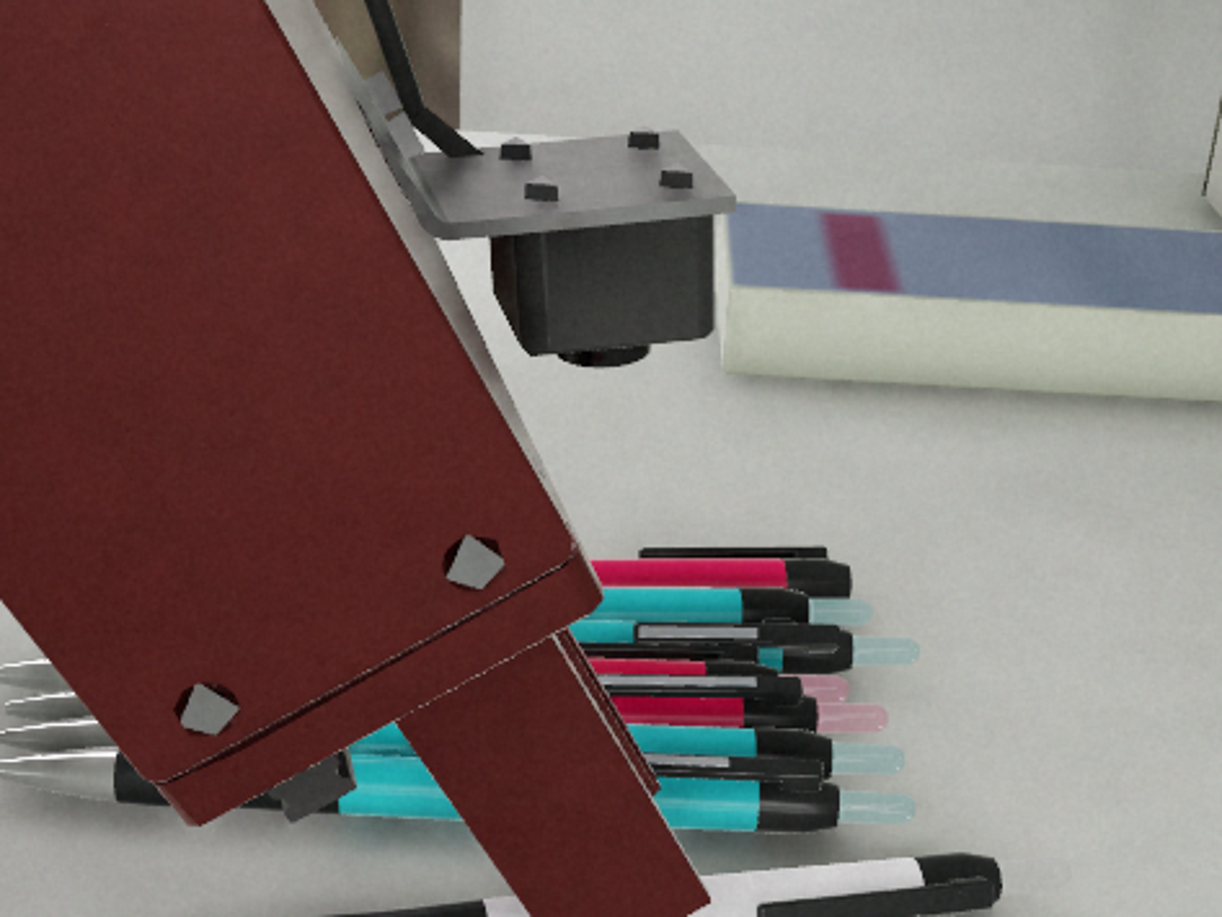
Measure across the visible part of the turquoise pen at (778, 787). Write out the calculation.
True size ~ 1.2 cm
Endpoints: (776, 833), (780, 759)
Size in the image = sqrt((780 - 776)**2 + (833 - 759)**2) = 74 px
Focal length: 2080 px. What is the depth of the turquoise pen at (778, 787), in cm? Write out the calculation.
Distance = focal length * true size / size in the image = 2080 * 1.2 / 74 = 33.7 cm
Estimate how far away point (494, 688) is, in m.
0.26
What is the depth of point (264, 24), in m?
0.15
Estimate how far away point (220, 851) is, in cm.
32.2
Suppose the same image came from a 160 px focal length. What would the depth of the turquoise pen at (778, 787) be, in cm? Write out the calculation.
Distance = focal length * true size / size in the image = 160 * 1.2 / 74 = 2.6 cm
